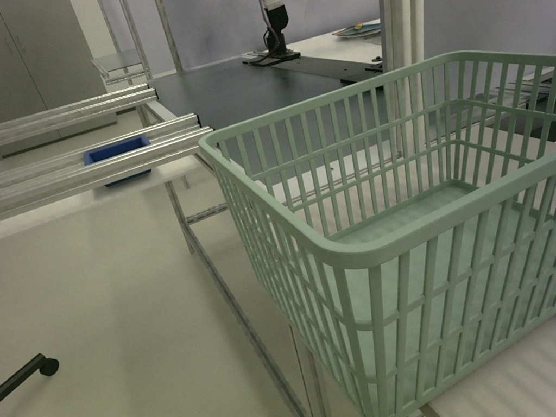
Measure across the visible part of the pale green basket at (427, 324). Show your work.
Physical span: about 23.3 cm
Edge pixels: (369, 78), (469, 372)
Span in the image = sqrt((469 - 369)^2 + (372 - 78)^2) = 311 px
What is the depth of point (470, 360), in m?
0.226
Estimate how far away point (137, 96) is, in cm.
108.3
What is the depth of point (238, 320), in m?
1.126
